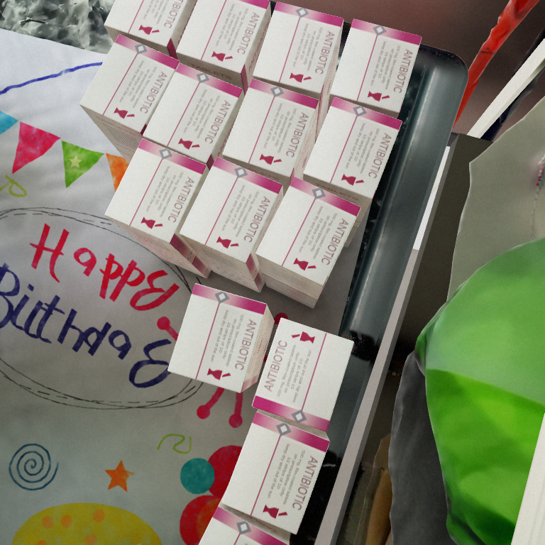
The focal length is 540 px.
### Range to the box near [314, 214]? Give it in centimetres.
41.6 centimeters

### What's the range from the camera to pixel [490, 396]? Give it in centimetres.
36.1 centimeters

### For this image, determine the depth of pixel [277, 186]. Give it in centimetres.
42.0 centimeters

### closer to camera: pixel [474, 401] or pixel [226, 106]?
Pixel [474, 401]

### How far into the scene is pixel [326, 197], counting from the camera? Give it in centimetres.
41.7 centimeters

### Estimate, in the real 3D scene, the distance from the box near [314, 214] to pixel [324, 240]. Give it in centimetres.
2.1 centimeters

